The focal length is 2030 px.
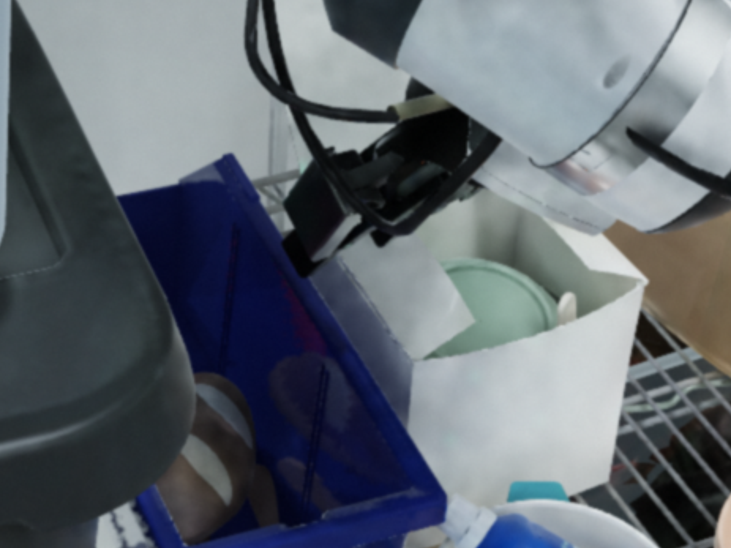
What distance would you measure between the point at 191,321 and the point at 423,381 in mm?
237

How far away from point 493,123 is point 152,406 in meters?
0.166

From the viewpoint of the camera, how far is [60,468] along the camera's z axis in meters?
0.734

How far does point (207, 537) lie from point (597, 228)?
323 millimetres

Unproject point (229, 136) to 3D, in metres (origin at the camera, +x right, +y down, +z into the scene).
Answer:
(-0.139, -0.141, 2.085)

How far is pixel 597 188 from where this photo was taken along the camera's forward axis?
0.720 meters

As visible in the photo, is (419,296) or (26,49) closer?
(26,49)

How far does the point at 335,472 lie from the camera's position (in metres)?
1.026

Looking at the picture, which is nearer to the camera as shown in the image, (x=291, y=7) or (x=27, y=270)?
(x=27, y=270)

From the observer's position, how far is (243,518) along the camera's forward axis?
42.61 inches

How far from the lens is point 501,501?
1093 mm

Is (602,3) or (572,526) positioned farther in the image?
(572,526)

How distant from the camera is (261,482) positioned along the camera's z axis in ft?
3.601

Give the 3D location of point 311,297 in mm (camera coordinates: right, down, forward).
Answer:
(-27, 12, 1033)

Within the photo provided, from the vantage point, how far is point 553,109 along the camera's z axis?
2.285ft

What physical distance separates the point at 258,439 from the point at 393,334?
0.491 ft

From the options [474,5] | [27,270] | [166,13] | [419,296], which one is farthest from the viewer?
[166,13]

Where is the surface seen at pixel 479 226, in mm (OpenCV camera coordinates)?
(64, -27, 1151)

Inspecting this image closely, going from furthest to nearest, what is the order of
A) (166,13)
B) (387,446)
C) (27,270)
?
(166,13), (387,446), (27,270)

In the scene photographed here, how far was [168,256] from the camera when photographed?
1200 millimetres

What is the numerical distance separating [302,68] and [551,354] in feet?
0.666

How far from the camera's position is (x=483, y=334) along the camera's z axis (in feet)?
3.520

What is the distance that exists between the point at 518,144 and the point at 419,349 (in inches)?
11.54
